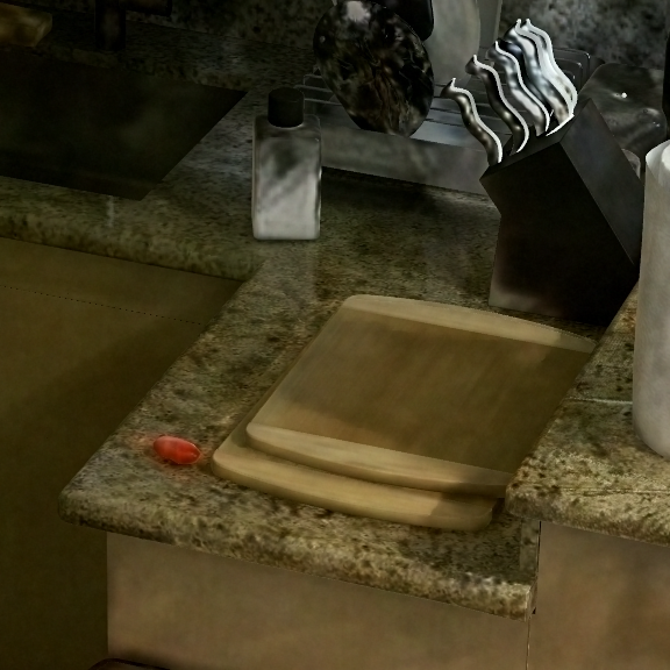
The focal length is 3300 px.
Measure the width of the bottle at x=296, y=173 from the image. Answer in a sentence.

That'd be about 0.3 feet.

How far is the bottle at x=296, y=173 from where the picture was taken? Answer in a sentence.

The bottle at x=296, y=173 sits about 12.5 feet away.

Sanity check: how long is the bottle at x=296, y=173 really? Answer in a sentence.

That's around 0.4 feet.

